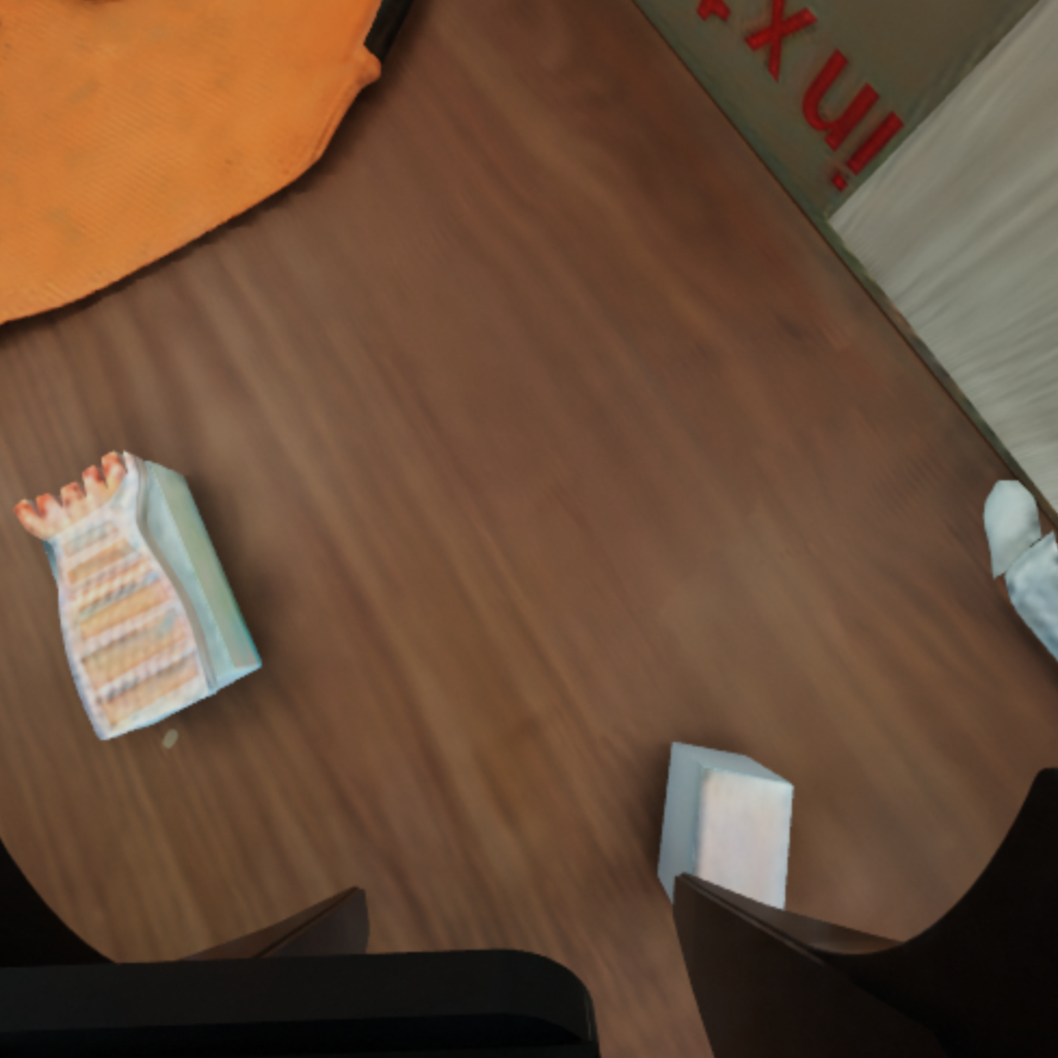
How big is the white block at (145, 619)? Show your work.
Actual size ≈ 7.2 cm
Edge pixels: (83, 471), (182, 707)
Apparent size = √((182 - 83)² + (707 - 471)²) = 256 px
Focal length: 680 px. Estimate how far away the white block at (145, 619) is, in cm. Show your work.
Depth = focal length · actual size / apparent size = 680 · 7.2 / 256 = 19.1 cm
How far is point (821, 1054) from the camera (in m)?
0.077
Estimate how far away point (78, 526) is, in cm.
18.8
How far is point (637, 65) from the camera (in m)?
0.250
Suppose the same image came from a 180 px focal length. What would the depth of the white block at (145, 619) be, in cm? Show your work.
Depth = focal length · actual size / apparent size = 180 · 7.2 / 256 = 5.1 cm
